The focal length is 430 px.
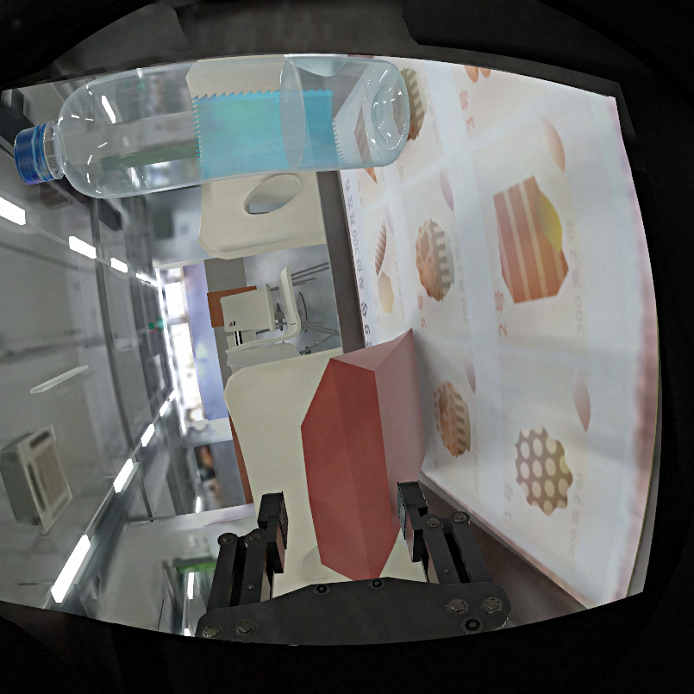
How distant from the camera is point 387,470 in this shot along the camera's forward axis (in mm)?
168

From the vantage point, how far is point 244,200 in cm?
45.4

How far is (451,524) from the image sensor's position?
0.465 ft

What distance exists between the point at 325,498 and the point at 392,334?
0.135 meters

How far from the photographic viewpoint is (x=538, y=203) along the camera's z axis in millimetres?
134

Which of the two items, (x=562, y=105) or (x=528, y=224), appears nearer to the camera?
(x=562, y=105)

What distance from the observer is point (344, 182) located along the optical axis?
0.322 metres

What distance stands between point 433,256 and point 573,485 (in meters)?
0.129

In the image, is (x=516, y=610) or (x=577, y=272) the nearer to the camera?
(x=577, y=272)

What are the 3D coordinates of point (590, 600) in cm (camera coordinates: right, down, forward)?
(9.6, 9.7, 12.7)

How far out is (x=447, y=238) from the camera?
19.6 centimetres

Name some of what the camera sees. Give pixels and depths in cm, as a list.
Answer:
- clear water bottle (270,133): 17.8 cm
- red box (357,434): 16.7 cm

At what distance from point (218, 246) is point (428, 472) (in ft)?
1.020

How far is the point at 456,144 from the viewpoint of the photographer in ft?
0.558

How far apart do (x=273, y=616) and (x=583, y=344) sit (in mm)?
127

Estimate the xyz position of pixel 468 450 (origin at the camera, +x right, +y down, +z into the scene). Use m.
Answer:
(0.063, 0.053, 0.212)

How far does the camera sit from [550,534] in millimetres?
152
